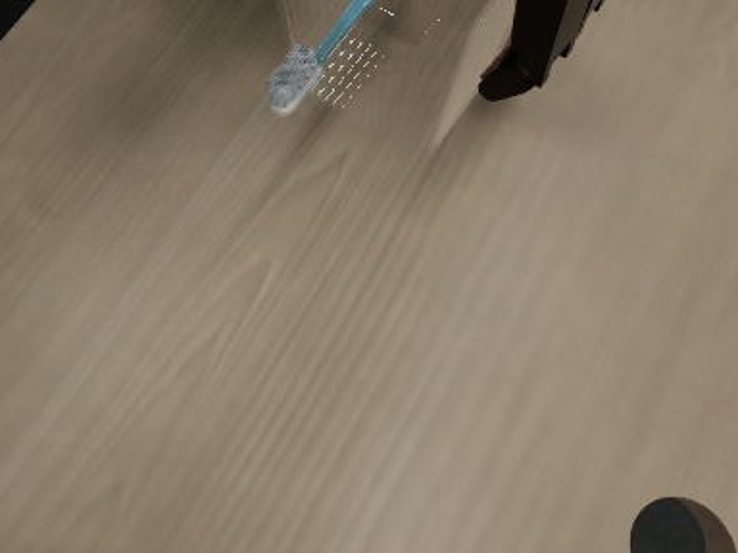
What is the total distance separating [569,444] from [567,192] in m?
0.144

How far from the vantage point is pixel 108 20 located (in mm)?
328

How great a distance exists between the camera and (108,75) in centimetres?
31.6

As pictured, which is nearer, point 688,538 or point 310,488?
point 310,488

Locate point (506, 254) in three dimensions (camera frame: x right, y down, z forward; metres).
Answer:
(0.079, -0.013, 0.288)

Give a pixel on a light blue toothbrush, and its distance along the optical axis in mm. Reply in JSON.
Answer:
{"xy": [306, 68], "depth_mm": 198}

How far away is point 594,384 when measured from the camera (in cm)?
26.9

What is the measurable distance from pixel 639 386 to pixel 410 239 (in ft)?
0.480

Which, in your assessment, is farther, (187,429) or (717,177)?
(717,177)

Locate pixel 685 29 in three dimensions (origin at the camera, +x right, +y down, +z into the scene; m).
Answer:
(0.205, -0.161, 0.331)

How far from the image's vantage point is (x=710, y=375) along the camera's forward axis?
0.272m

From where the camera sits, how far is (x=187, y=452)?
0.254m

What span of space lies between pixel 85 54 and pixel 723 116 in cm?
41.9

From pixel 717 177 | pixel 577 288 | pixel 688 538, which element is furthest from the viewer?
pixel 688 538

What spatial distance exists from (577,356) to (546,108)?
0.156 meters

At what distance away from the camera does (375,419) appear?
26.1cm

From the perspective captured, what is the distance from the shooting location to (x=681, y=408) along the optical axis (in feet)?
0.876

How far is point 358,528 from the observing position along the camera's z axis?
0.810ft
